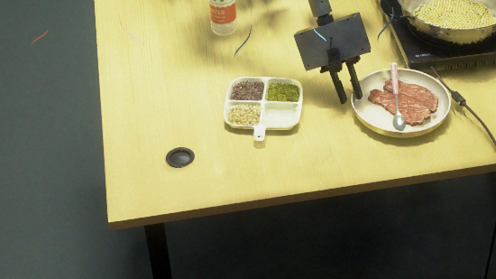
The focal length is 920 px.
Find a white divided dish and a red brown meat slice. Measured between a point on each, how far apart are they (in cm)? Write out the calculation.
White divided dish: at (275, 110), depth: about 198.9 cm
Red brown meat slice: at (411, 117), depth: about 194.3 cm
Difference in the image plane: about 29.0 cm
Depth difference = 198.9 - 194.3 = 4.6 cm
Straight-line distance = sqrt(difference in the image plane^2 + depth difference^2) = sqrt(29.0^2 + 4.6^2) = 29.4 cm
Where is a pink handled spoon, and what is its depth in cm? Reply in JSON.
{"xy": [401, 123], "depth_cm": 193.9}
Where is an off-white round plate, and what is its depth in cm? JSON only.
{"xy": [380, 120], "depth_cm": 195.3}
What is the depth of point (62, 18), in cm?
355.1
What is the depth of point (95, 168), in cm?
291.5
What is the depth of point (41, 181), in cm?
287.5
